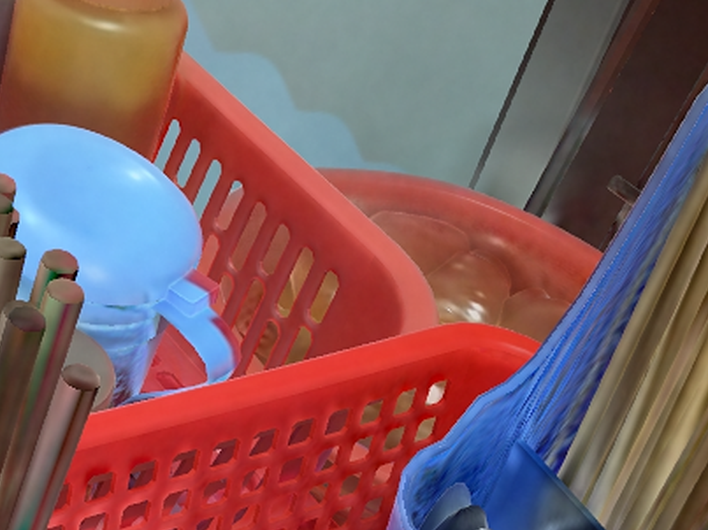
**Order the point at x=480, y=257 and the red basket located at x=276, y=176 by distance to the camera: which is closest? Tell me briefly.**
The red basket located at x=276, y=176, it seems.

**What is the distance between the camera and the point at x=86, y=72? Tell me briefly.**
58.5cm or so.

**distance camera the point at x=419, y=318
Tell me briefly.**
The depth is 55.3cm.

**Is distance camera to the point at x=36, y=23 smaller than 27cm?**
Nope.

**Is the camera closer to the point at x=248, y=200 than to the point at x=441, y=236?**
Yep.

